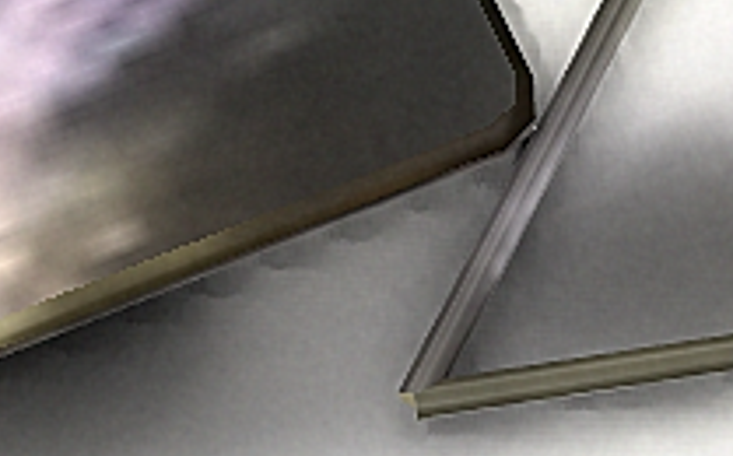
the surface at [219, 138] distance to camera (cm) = 34.4
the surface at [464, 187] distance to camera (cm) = 34.9
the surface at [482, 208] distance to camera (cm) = 34.8
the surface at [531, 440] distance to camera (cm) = 33.3
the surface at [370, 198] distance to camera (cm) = 34.2
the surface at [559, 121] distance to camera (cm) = 34.7
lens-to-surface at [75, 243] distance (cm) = 33.9
